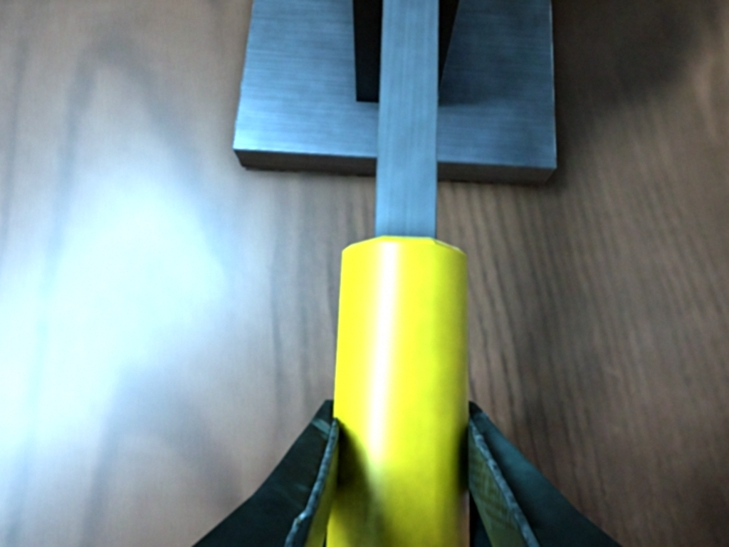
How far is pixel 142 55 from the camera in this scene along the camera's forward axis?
20.3 cm

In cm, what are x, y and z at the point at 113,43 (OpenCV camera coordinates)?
(-9.9, -9.1, 20.5)

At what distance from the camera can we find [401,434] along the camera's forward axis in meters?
0.078

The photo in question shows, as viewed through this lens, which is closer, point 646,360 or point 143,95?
point 646,360

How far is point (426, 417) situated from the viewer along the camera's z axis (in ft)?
0.258

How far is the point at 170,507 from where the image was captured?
0.160 meters

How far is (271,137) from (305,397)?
0.088m

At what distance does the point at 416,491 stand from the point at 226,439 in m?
0.106

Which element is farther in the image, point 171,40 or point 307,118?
point 171,40

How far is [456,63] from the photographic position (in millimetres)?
184

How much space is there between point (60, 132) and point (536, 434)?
200 mm

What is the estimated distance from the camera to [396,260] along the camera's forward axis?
0.278 ft

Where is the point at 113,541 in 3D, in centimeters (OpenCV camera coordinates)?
(-7.6, 8.2, 15.8)

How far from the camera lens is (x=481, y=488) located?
0.244 feet

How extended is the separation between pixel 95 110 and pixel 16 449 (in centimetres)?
12.3

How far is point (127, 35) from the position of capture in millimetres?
206

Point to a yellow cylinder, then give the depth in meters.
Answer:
(388,498), 0.076 meters

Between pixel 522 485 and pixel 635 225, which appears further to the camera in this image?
pixel 635 225
